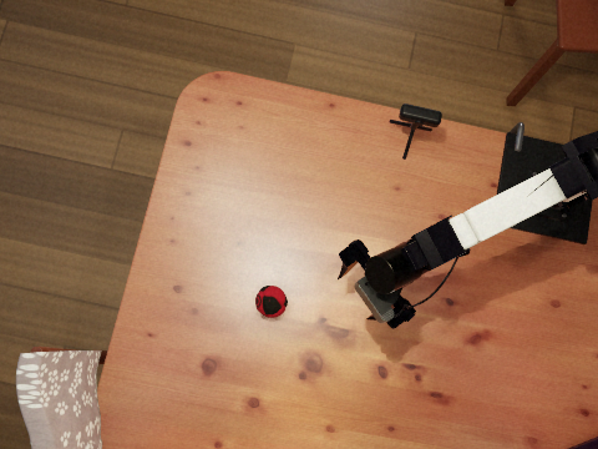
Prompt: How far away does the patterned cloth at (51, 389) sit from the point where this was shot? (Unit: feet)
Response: 3.6 feet

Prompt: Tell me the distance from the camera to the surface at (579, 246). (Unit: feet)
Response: 4.4 feet

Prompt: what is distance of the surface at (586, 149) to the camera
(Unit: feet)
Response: 2.9 feet

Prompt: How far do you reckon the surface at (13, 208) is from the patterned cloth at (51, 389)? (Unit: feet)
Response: 3.7 feet

